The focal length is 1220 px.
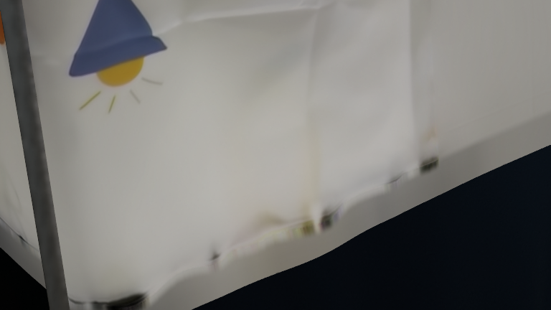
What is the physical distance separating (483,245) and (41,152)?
840 mm

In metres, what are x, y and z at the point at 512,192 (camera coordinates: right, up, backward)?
(0.360, -0.057, -1.854)

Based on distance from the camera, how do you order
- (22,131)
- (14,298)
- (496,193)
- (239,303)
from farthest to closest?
(496,193), (14,298), (239,303), (22,131)

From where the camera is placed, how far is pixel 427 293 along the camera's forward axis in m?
1.808

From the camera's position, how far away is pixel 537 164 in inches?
73.41

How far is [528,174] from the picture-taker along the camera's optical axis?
6.103 feet

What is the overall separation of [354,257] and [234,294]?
0.657ft

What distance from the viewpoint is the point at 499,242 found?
6.179ft

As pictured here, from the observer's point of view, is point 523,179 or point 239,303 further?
point 523,179

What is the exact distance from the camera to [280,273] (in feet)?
5.251

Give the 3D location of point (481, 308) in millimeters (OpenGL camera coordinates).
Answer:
(325, -242, -1922)

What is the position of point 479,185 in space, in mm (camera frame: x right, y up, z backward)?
(301, -45, -1803)

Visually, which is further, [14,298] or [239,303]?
[14,298]

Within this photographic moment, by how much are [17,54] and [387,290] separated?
0.757 m

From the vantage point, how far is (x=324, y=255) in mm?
1632

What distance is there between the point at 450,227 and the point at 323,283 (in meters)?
0.249

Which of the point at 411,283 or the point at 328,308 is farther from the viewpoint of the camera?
the point at 411,283

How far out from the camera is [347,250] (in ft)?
5.456

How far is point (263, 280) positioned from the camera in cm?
158.9

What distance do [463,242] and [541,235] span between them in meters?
0.180

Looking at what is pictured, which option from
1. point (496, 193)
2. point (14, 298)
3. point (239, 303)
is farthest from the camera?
point (496, 193)

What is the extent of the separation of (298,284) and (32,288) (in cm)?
35.4

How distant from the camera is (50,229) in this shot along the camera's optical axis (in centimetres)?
129.2
